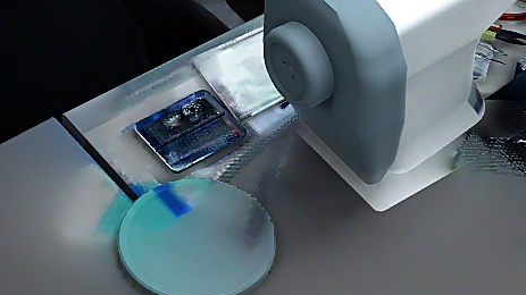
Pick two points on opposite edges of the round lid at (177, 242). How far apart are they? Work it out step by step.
True size ≈ 15.1 cm
Edge pixels: (117, 242), (275, 242)
Size in pixels = 275 - 117 = 158 px
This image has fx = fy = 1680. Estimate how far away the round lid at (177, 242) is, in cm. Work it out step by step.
Depth = focal length × true size / size in pixels = 1680 × 15.1 / 158 = 160.6 cm
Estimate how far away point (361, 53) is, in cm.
146.7
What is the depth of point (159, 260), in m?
1.59
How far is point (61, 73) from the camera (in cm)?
207.2
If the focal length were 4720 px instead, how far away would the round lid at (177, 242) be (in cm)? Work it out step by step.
Depth = focal length × true size / size in pixels = 4720 × 15.1 / 158 = 451.1 cm
